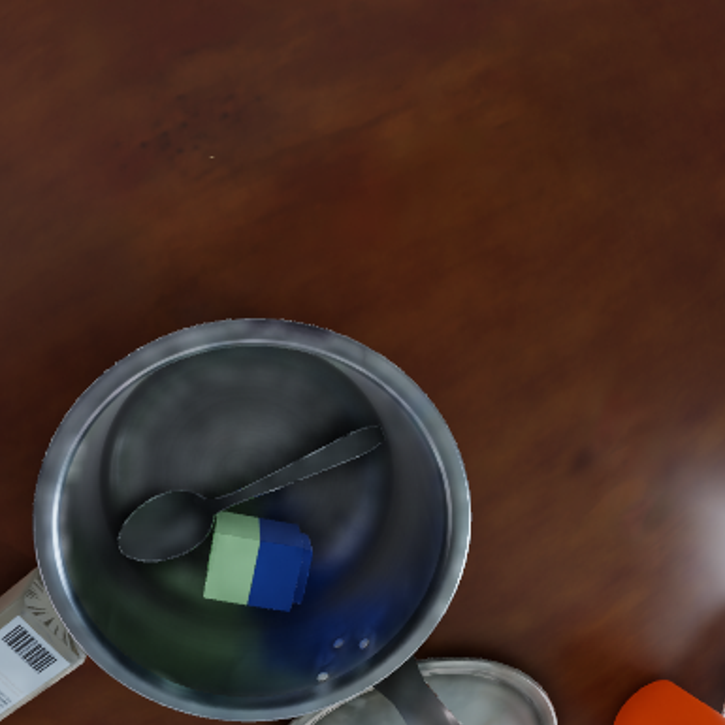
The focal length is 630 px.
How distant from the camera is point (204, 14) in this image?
0.25 metres

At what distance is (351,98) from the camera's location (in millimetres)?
273

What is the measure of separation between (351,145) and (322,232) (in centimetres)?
4.3

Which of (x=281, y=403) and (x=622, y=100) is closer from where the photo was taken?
(x=281, y=403)

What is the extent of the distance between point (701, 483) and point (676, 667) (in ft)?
0.47

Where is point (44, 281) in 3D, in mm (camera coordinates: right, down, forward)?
(-142, -37, 253)

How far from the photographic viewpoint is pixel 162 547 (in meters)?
0.27

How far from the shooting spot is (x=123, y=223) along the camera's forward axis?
0.846ft

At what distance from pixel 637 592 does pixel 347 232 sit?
27.9 centimetres

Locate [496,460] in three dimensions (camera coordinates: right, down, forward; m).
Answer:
(0.069, 0.050, 0.313)

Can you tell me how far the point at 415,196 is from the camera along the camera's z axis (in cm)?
28.5

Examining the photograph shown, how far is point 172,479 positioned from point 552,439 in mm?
193

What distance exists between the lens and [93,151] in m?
0.25

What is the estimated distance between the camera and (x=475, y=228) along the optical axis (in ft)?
0.96

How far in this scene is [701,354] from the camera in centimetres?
33.6

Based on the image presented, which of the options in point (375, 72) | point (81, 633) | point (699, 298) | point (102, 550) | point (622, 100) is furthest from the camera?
point (699, 298)

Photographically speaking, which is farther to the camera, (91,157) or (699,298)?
(699,298)

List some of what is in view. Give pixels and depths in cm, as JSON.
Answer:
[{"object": "dark spoon", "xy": [164, 539], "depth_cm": 26.9}]
